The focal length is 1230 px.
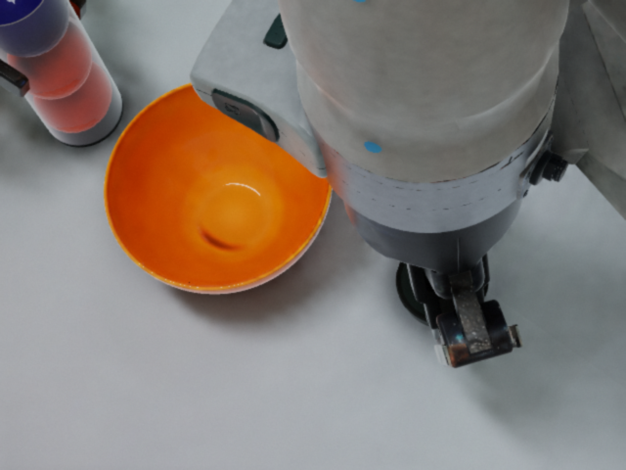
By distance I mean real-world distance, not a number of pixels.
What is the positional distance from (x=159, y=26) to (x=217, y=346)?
196mm

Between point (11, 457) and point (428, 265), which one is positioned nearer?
point (428, 265)

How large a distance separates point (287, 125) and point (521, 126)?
0.085 meters

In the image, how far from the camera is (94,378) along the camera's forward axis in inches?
25.04

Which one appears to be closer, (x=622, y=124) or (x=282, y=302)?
(x=622, y=124)

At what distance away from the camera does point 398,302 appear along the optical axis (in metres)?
0.632

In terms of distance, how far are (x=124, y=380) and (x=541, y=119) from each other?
1.018 ft

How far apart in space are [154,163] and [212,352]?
0.341 ft

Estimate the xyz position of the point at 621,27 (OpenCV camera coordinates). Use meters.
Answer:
(0.091, -0.061, 0.364)

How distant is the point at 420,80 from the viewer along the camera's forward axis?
336 millimetres

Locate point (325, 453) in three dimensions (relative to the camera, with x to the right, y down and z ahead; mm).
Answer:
(6, 108, 608)

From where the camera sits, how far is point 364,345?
626 mm

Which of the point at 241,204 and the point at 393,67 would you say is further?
the point at 241,204

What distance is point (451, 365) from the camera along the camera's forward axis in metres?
0.508

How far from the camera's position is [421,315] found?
0.615 meters

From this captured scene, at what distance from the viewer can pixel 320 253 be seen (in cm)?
64.7

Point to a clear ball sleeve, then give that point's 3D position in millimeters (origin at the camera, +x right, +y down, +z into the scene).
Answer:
[52, 28], at (-123, -97, 582)

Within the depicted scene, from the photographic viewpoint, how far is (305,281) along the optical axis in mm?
642
